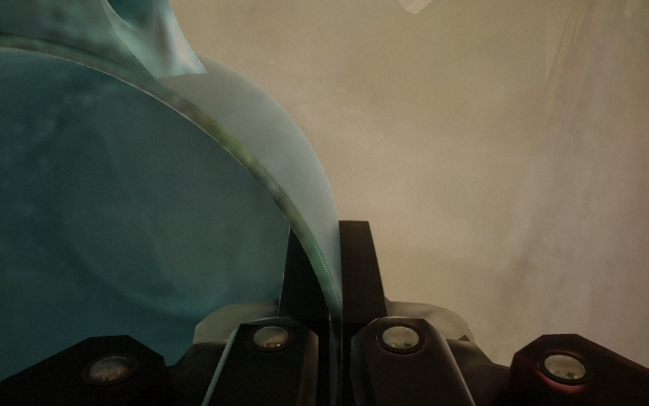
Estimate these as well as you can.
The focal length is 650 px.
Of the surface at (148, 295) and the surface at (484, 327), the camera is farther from the surface at (484, 327).
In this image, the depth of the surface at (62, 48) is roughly 0.083 m.
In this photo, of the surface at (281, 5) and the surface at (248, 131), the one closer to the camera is the surface at (248, 131).
